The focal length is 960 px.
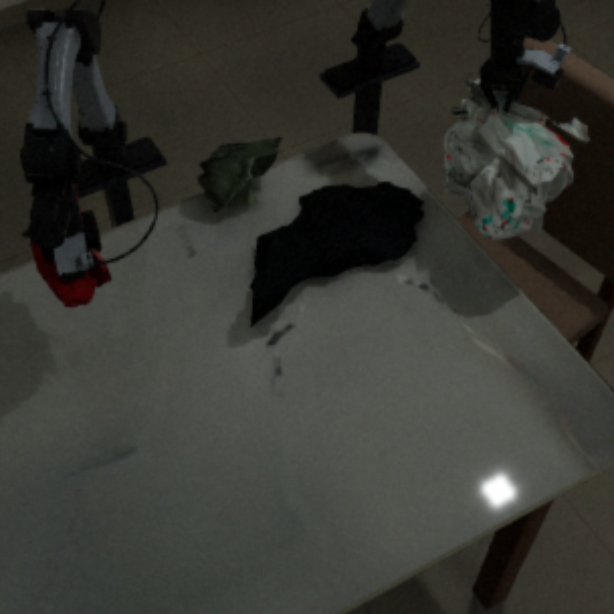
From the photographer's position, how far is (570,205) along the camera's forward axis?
2191 mm

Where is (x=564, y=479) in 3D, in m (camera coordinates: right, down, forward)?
(0.430, 0.289, 1.608)

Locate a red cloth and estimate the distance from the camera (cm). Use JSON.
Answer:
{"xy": [73, 289], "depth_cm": 157.0}

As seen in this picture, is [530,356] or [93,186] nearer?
[530,356]

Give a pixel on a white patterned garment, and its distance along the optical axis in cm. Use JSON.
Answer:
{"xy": [526, 168], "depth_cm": 171.7}

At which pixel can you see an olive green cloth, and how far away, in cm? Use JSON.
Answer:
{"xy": [219, 188], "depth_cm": 193.5}

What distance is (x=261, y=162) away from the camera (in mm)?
1958

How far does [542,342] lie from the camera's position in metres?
1.789

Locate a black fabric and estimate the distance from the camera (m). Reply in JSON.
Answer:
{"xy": [324, 223], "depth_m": 1.932}

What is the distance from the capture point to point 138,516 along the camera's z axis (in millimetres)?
1552

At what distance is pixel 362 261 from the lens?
188.6 centimetres

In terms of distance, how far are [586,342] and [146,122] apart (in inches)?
67.98

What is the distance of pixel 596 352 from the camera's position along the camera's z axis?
2.757 meters

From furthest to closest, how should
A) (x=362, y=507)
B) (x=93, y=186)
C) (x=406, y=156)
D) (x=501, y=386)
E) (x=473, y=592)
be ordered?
1. (x=406, y=156)
2. (x=473, y=592)
3. (x=93, y=186)
4. (x=501, y=386)
5. (x=362, y=507)

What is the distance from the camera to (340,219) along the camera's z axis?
193.4cm

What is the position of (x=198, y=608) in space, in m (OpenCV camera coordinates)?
(-0.167, 0.467, 1.454)

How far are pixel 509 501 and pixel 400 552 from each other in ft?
0.676

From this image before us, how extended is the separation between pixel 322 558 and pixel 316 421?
0.259 metres

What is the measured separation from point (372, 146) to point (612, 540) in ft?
3.766

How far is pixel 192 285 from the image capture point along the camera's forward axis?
1.864 metres
